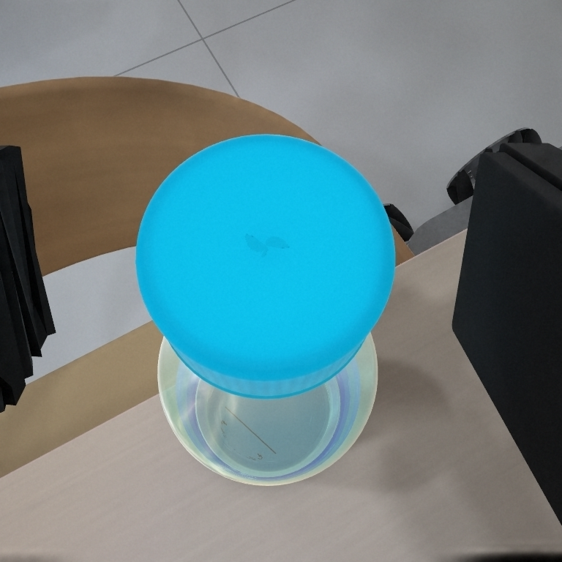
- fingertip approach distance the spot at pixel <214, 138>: 309 mm.
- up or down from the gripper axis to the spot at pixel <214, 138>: Down.
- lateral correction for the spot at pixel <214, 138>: Left by 30 mm.
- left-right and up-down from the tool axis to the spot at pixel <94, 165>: Left by 112 mm, down by 77 mm.
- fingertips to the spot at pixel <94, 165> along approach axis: 318 mm.
